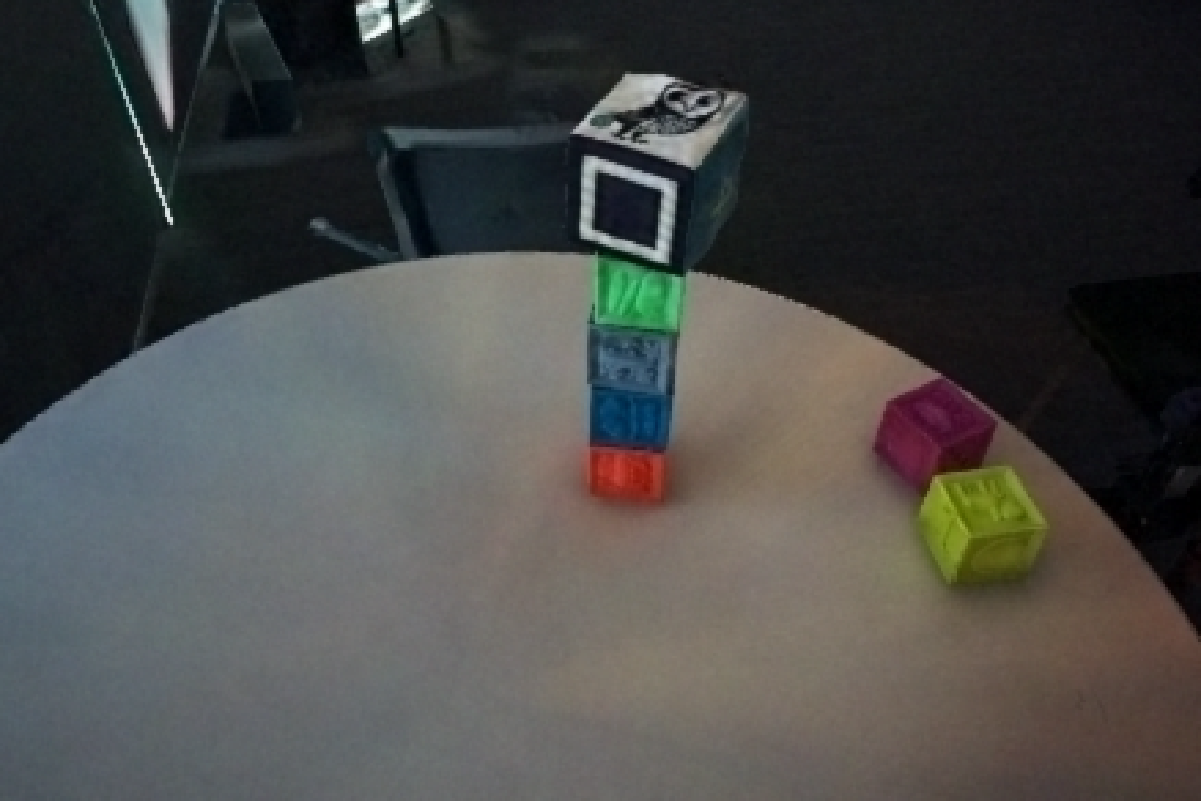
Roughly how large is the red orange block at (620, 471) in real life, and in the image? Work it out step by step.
Actual size: about 5.5 cm
Edge pixels: (589, 469), (666, 476)
Size in the image = sqrt((666 - 589)^2 + (476 - 469)^2) = 77 px
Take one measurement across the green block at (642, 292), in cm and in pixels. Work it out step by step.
Actual size: about 5.3 cm
Edge pixels: (595, 288), (682, 297)
Size in the image = sqrt((682 - 595)^2 + (297 - 288)^2) = 87 px
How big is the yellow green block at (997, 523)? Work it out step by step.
Actual size: about 8.2 cm
Edge pixels: (921, 533), (1044, 517)
Size in the image = sqrt((1044 - 921)^2 + (533 - 517)^2) = 124 px
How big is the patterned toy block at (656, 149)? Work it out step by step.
Actual size: about 10.9 cm
Edge pixels: (630, 263), (673, 77)
Size in the image = sqrt((673 - 630)^2 + (263 - 77)^2) = 191 px
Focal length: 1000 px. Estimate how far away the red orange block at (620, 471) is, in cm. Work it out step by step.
Distance from the camera = focal length * actual size / size in the image = 1000 * 5.5 / 77 = 71.4 cm
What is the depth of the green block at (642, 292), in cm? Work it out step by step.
Distance from the camera = focal length * actual size / size in the image = 1000 * 5.3 / 87 = 60.9 cm
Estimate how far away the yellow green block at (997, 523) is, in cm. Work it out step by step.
Distance from the camera = focal length * actual size / size in the image = 1000 * 8.2 / 124 = 66.1 cm
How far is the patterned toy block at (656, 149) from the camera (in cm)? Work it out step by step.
Distance from the camera = focal length * actual size / size in the image = 1000 * 10.9 / 191 = 57.1 cm
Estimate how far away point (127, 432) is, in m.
0.818
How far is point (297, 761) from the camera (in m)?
0.607
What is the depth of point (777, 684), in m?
0.623
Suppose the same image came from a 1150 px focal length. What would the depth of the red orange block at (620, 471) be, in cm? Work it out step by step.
Distance from the camera = focal length * actual size / size in the image = 1150 * 5.5 / 77 = 82.1 cm
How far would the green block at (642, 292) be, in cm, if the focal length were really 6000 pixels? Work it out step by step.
Distance from the camera = focal length * actual size / size in the image = 6000 * 5.3 / 87 = 365.5 cm
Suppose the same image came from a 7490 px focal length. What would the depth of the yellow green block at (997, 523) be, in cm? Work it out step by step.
Distance from the camera = focal length * actual size / size in the image = 7490 * 8.2 / 124 = 495.3 cm
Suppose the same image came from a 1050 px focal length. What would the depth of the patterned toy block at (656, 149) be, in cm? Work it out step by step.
Distance from the camera = focal length * actual size / size in the image = 1050 * 10.9 / 191 = 59.9 cm
